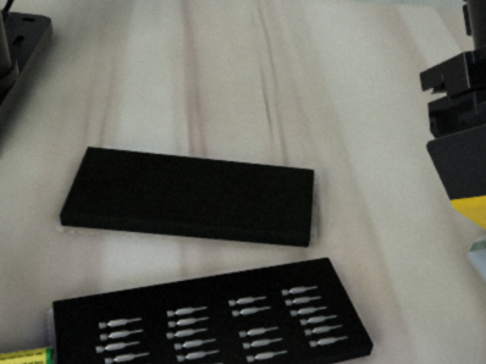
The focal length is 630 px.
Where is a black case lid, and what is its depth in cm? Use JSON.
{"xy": [263, 207], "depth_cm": 37.5}
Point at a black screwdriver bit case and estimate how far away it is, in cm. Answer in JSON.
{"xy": [137, 356], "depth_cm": 29.2}
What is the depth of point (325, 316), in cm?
32.1
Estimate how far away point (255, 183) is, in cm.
39.0
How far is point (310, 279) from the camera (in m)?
0.340
